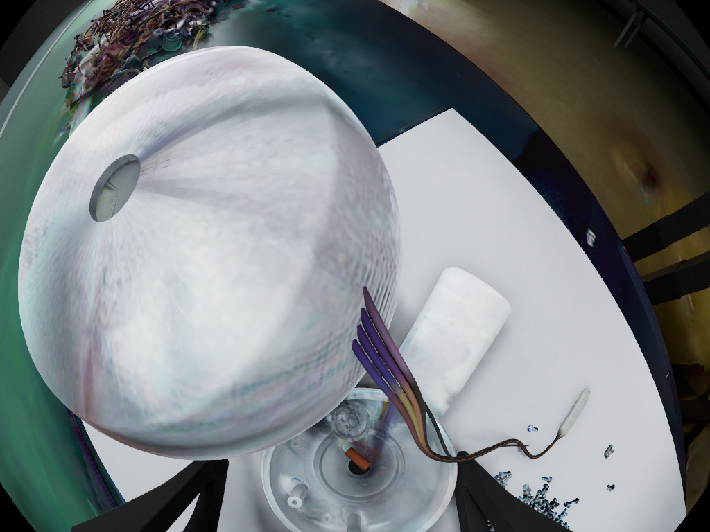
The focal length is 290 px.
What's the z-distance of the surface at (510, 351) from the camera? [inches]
Around 5.1 inches.

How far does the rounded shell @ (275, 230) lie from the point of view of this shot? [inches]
I'd say 1.3 inches.

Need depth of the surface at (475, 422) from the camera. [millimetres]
Roughly 119 millimetres.

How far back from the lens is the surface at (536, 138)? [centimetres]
The camera is 17.0 centimetres from the surface at (536, 138).

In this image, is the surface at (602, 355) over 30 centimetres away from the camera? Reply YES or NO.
NO.

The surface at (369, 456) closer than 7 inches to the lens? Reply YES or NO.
YES.

